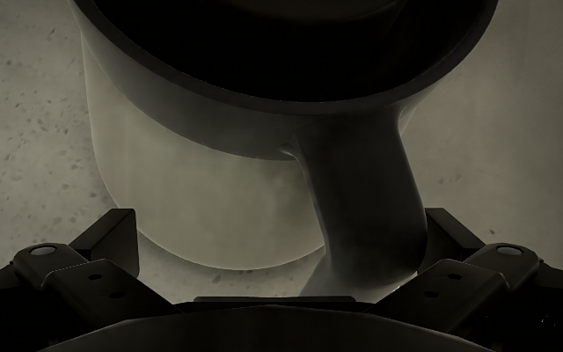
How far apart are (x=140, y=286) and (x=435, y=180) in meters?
0.27

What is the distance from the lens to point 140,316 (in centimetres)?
7.2

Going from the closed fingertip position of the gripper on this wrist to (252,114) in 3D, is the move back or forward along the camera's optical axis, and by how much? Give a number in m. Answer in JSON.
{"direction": "back", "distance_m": 0.043}

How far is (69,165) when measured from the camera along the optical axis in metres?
0.29

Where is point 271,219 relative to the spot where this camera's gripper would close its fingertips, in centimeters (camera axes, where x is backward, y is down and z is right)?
(-3.1, 0.0, -0.3)

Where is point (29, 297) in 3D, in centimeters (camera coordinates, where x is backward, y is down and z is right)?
(-10.5, 2.5, -5.2)

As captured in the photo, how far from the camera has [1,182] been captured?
0.910ft

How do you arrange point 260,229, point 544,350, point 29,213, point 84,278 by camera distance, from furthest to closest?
point 29,213 > point 260,229 > point 544,350 > point 84,278

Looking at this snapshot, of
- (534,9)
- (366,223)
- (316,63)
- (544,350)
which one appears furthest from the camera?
(534,9)

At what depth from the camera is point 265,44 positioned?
0.446 feet

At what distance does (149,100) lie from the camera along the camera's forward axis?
0.14 meters

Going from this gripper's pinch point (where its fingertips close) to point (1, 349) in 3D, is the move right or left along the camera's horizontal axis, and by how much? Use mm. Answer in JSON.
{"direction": "left", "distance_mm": 56}

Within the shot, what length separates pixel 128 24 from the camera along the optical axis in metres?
0.15

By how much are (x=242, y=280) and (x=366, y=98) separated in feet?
0.58

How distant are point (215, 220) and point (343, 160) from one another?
86mm

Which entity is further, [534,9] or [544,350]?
[534,9]

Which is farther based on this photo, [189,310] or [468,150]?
[468,150]

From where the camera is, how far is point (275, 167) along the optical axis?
0.16m

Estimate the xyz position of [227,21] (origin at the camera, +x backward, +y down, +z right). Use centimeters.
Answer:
(-13.1, -3.9, -1.4)

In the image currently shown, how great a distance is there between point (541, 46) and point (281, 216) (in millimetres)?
279

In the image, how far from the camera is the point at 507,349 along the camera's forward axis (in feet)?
0.35

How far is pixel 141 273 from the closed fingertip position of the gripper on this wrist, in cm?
13.3

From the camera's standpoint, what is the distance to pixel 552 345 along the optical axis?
10.5cm

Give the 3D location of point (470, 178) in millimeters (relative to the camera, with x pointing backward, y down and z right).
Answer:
(-325, 1, 120)

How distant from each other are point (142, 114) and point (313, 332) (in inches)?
5.50

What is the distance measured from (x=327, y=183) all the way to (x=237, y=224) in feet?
0.26

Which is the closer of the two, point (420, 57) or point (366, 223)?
point (366, 223)
